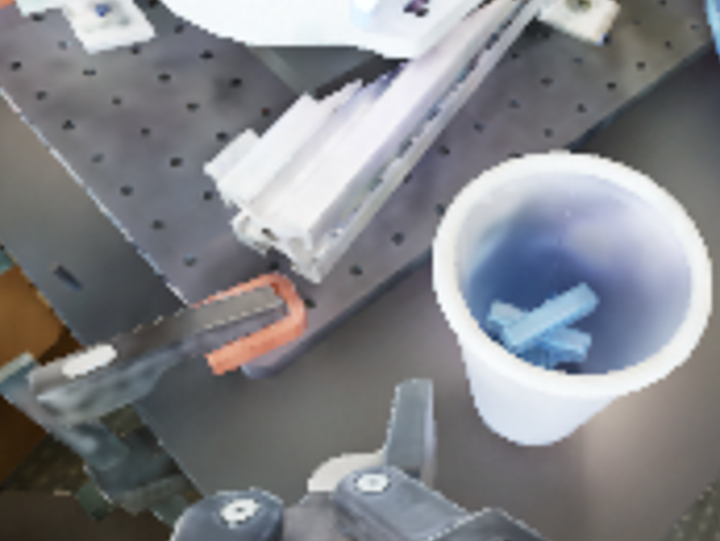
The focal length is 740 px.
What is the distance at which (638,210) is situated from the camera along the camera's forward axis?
0.795ft

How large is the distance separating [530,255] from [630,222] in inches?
1.75

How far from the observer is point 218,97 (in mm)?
398

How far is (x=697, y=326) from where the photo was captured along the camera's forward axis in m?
0.208

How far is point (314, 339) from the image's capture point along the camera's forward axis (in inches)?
12.96

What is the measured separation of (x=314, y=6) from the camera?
325mm

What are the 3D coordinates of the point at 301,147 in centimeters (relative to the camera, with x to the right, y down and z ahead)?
(-1.9, -5.1, 32.4)

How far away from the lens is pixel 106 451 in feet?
1.156

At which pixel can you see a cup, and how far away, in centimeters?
(489, 251), 26.7 centimeters

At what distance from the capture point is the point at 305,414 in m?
0.319

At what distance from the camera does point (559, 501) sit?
0.289m

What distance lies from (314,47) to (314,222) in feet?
0.286

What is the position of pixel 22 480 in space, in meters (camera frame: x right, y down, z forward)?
(-0.400, 0.266, 1.028)
